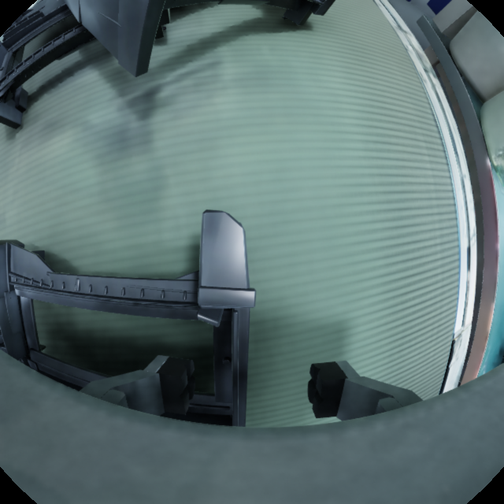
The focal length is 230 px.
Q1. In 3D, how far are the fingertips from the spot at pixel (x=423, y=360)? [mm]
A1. 190 millimeters

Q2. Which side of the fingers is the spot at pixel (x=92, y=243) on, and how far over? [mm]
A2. 106 millimeters to the left

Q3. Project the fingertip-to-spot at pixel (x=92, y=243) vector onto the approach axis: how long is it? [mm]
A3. 40 millimeters

